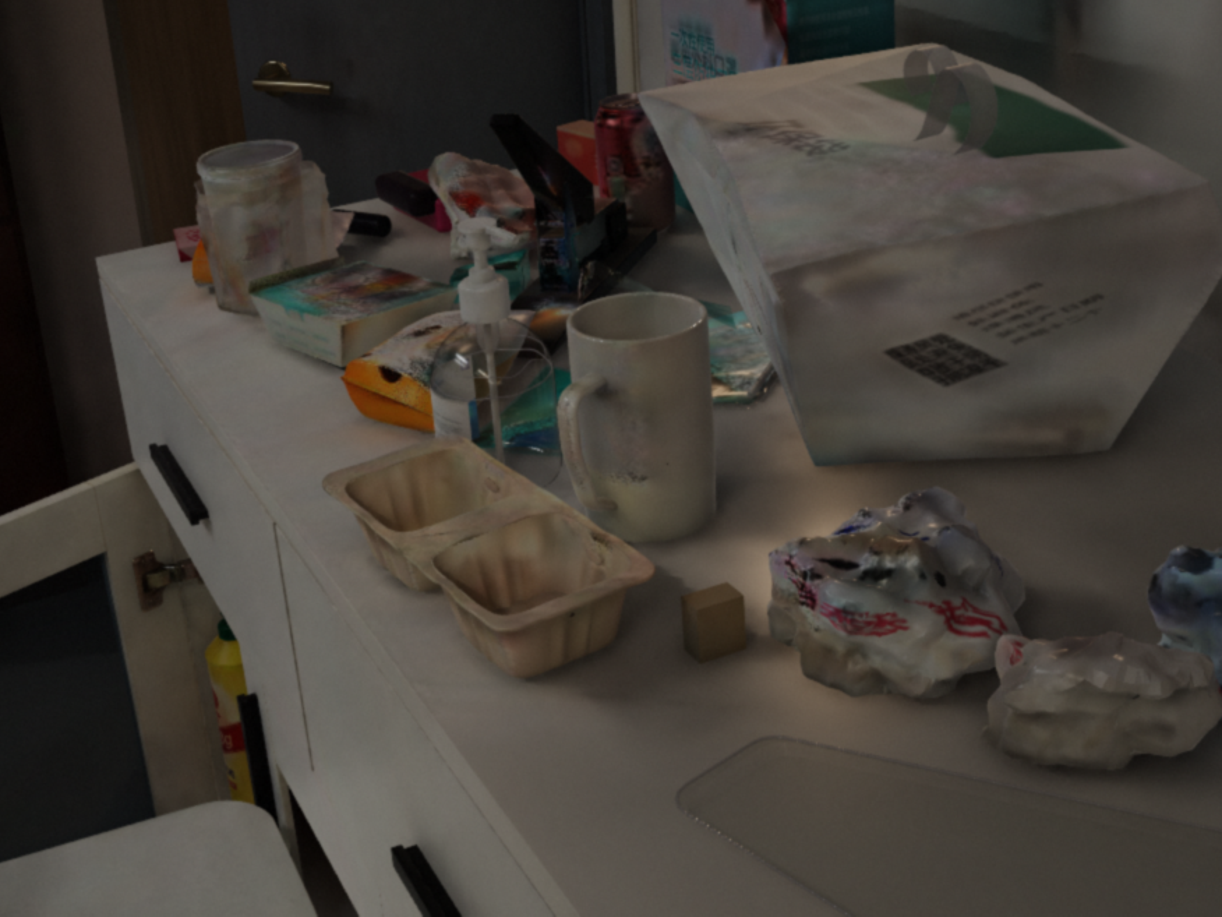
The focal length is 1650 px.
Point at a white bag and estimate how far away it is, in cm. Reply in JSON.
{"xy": [847, 251], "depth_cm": 88.4}
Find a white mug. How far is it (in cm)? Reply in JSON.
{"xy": [614, 437], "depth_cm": 90.0}
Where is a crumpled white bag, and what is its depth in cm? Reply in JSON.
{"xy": [860, 628], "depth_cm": 73.2}
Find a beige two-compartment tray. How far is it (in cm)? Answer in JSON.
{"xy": [474, 539], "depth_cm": 85.3}
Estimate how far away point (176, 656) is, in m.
1.693
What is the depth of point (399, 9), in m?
2.160
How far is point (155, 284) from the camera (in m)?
1.465
